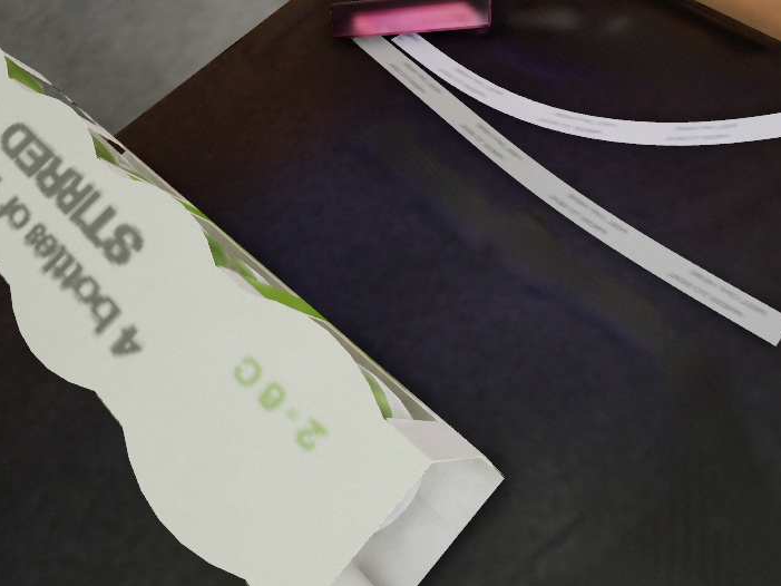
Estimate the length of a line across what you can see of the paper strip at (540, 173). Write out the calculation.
Actual span ≈ 24.6 cm
Endpoints: (368, 54), (780, 338)
Span in pixels = √((780 − 368)² + (338 − 54)²) = 500 px
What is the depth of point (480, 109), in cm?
28.8
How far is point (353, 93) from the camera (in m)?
0.31
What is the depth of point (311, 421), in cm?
12.6
